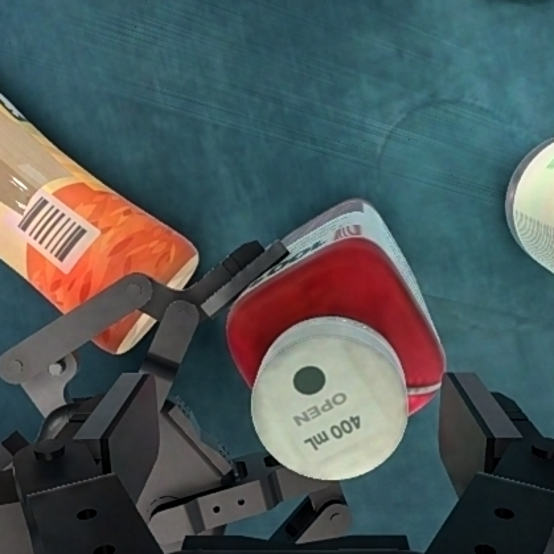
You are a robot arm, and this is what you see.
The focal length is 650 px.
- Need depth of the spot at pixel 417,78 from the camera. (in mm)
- about 319 mm
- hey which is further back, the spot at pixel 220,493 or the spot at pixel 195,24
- the spot at pixel 195,24
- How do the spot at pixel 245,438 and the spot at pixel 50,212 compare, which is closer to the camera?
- the spot at pixel 50,212
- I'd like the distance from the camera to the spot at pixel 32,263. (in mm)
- about 297 mm
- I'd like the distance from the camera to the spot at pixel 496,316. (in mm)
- about 338 mm
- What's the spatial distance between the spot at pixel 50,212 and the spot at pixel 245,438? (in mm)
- about 165 mm
